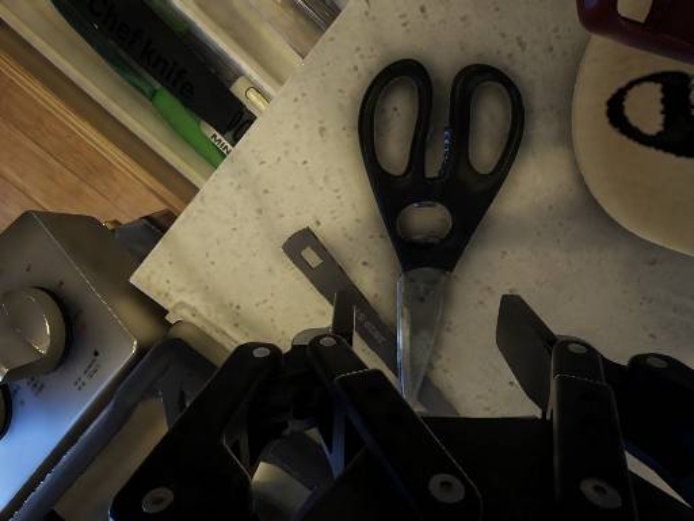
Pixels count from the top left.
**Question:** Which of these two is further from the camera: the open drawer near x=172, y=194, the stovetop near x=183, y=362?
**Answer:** My answer is the open drawer.

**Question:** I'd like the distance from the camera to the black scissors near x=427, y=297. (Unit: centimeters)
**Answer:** 24.6 centimetres from the camera.

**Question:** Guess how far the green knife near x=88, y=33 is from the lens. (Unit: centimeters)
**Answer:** The depth is 35.1 centimetres.

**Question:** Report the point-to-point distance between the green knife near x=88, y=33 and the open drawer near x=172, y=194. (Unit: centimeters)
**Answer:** About 16.8 centimetres.

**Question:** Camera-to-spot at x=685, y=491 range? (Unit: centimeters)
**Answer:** 10.4 centimetres from the camera.

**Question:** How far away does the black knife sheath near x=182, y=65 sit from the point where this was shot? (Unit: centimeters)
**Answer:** The black knife sheath near x=182, y=65 sits about 35.1 centimetres away.

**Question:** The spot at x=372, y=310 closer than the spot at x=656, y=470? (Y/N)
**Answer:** N

